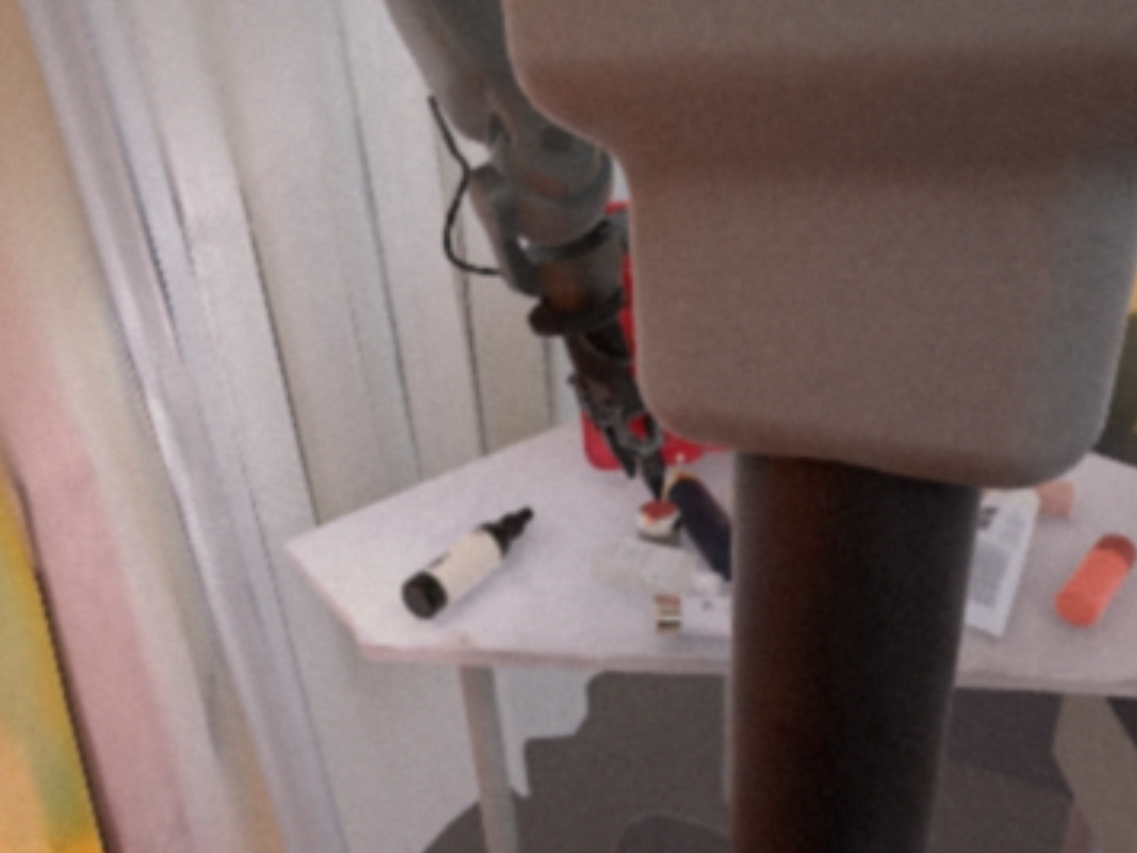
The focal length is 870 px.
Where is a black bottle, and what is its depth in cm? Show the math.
Pixel: (426, 605)
Edge pixels: (409, 607), (507, 528)
Apparent size = √((507 − 409)² + (607 − 528)²) = 126 px
Physical size ≈ 11.7 cm
Distance = focal length × physical size ÷ apparent size = 870 × 11.7 ÷ 126 = 80.8 cm
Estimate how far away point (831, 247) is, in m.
0.359
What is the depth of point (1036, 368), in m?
0.344
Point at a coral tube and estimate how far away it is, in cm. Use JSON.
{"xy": [1109, 567], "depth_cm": 69.8}
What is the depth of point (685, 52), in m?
0.330
